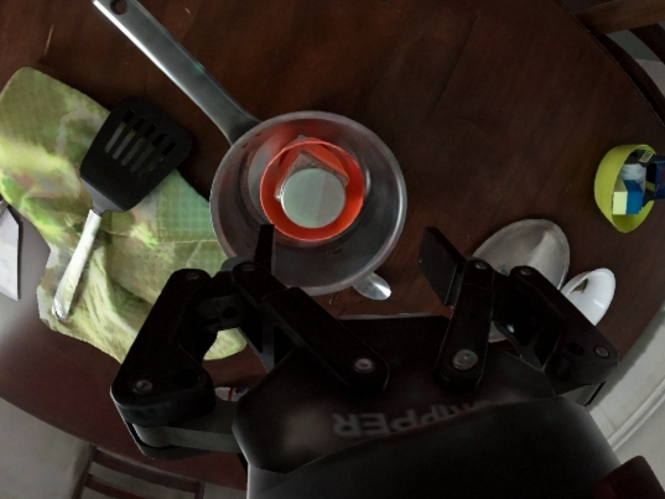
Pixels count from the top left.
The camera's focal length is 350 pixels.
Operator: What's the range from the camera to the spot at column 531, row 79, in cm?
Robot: 31.3 cm
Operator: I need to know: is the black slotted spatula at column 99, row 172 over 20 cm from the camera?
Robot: yes
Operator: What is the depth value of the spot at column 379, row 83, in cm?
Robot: 30.3 cm
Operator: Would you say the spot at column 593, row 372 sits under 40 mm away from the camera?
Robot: no
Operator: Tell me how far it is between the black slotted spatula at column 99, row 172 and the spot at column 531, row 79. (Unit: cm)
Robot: 44.7 cm
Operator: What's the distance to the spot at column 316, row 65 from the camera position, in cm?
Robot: 28.9 cm
